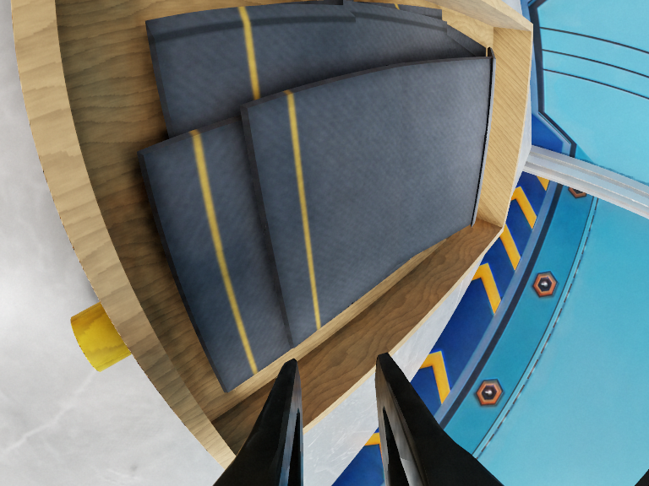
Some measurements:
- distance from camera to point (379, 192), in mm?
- 147 mm.
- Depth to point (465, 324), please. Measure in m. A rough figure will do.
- 0.49 m.
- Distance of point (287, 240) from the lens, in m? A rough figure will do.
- 0.12 m.
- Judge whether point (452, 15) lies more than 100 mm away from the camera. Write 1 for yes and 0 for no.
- 1
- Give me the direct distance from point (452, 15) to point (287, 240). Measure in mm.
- 184 mm.
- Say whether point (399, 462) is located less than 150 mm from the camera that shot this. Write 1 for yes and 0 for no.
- 1
